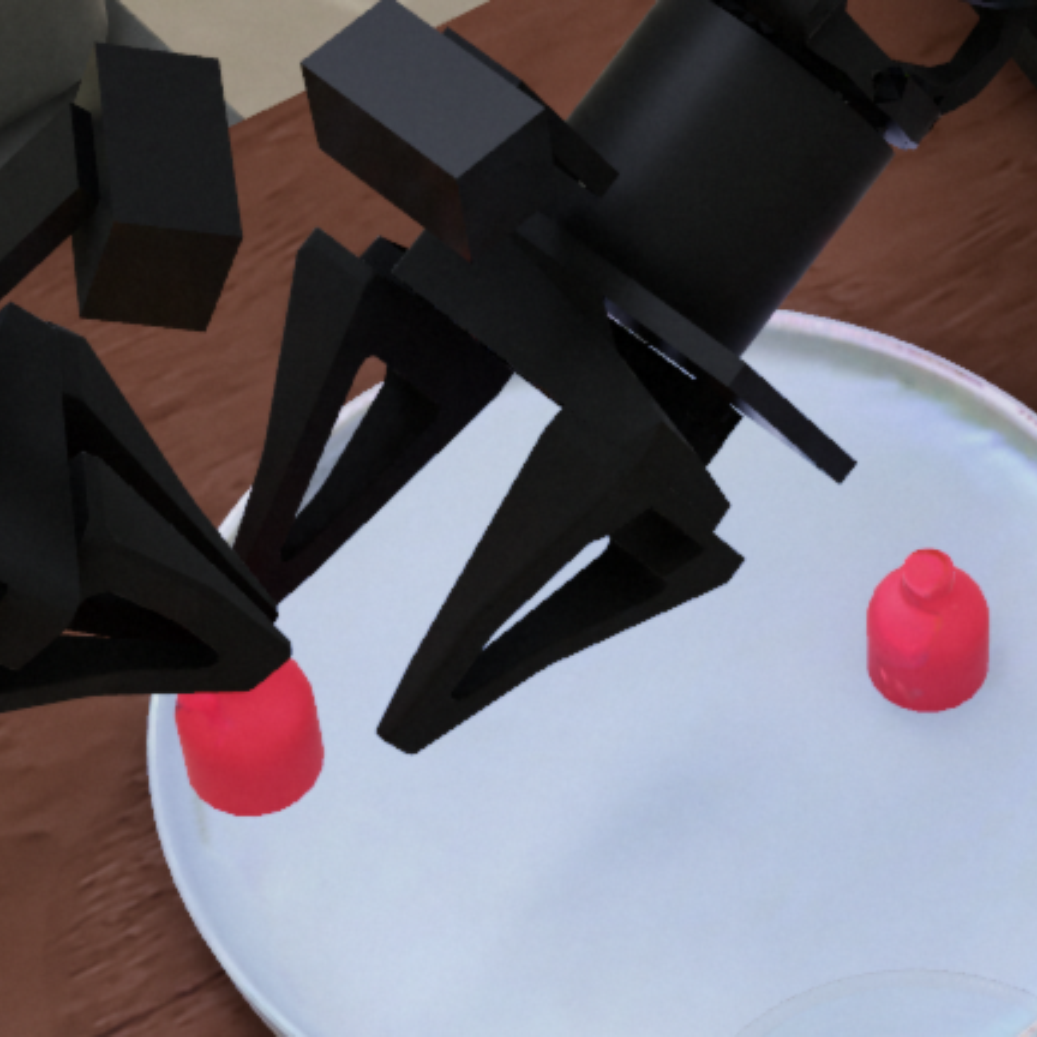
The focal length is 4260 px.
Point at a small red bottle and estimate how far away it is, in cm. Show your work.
Location: (944, 646)
Endpoints: (866, 630), (988, 630)
Span in pixels = 988 - 866 = 122 px
Actual span ~ 2.8 cm
Depth = focal length * actual span / span in pixels = 4260 * 2.8 / 122 = 97.8 cm
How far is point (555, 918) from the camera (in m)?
0.945
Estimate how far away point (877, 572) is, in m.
0.999
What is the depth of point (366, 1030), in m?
0.930
